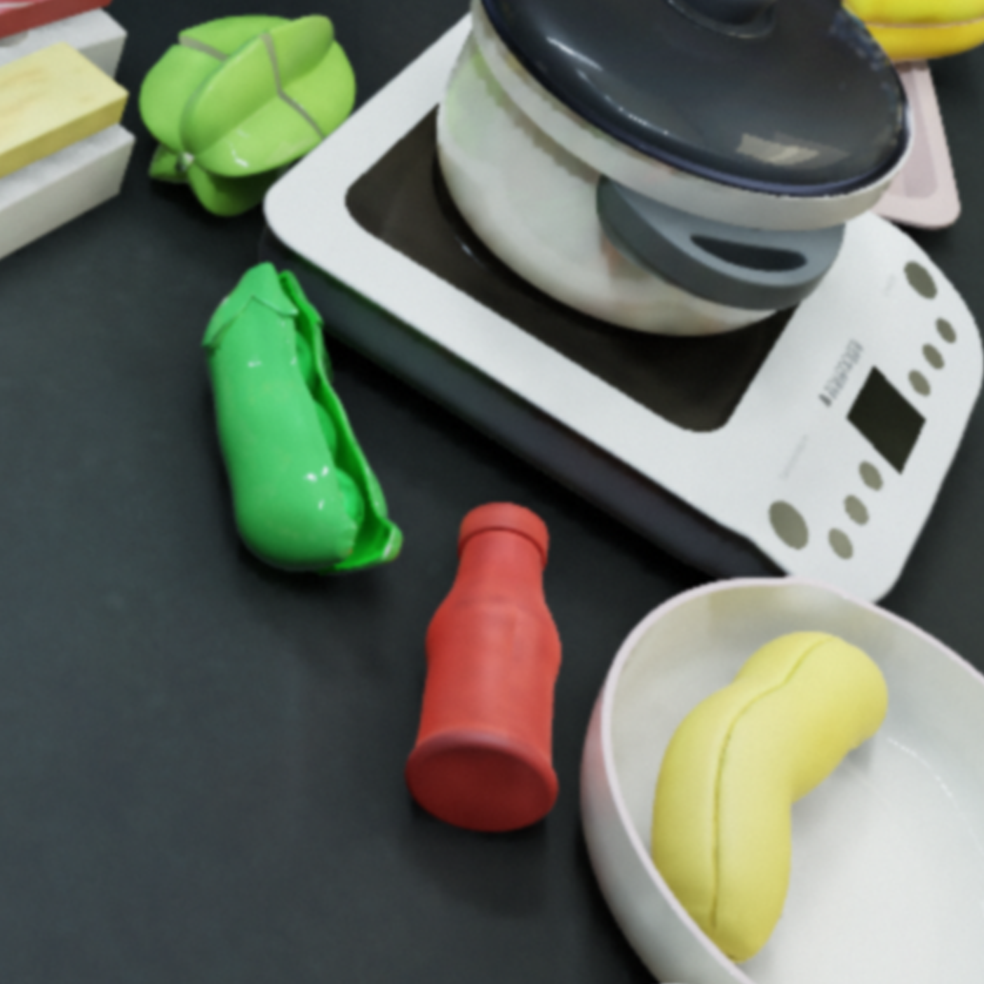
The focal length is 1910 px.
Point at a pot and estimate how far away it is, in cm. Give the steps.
Location: (576, 221)
Edge pixels: (437, 123), (842, 240)
Apparent size = √((842 − 437)² + (240 − 123)²) = 422 px
Actual size ≈ 10.5 cm
Distance from the camera = focal length × actual size ÷ apparent size = 1910 × 10.5 ÷ 422 = 47.5 cm
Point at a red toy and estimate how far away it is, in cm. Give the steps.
Location: (492, 639)
Edge pixels: (427, 665), (558, 668)
Apparent size = √((558 − 427)² + (668 − 665)²) = 131 px
Actual size ≈ 2.9 cm
Distance from the camera = focal length × actual size ÷ apparent size = 1910 × 2.9 ÷ 131 = 42.3 cm
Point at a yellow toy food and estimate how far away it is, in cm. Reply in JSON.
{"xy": [696, 832], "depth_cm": 38.8}
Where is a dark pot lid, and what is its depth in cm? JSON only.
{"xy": [672, 29], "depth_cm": 45.8}
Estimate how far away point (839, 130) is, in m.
0.455
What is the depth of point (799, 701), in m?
0.412
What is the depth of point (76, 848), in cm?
37.8
